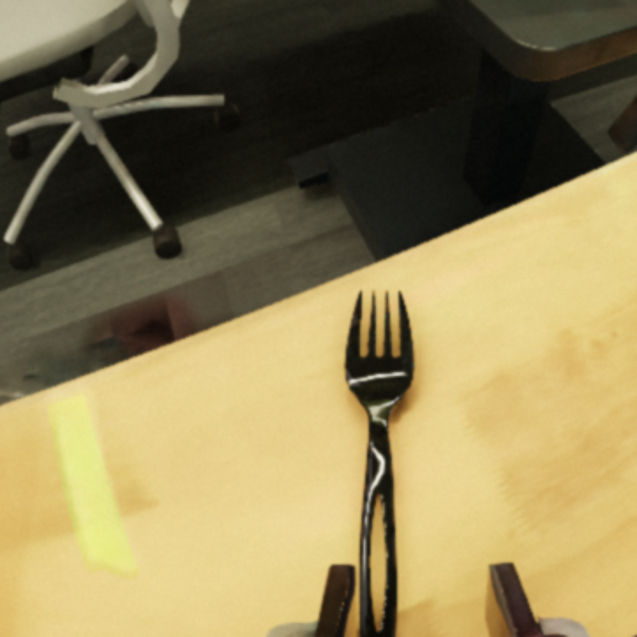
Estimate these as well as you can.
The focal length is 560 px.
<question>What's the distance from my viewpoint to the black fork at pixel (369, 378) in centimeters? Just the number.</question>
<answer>23.0</answer>
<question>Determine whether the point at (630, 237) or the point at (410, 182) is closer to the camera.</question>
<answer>point at (630, 237)</answer>
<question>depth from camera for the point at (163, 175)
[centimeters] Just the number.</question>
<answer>128.1</answer>
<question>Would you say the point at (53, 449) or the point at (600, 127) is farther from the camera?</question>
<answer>point at (600, 127)</answer>
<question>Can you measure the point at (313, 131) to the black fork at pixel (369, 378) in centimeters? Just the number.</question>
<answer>116.4</answer>
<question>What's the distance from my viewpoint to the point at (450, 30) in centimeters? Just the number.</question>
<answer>142.4</answer>
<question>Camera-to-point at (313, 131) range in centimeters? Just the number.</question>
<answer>129.5</answer>
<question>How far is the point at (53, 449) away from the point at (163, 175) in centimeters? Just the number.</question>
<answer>113.6</answer>
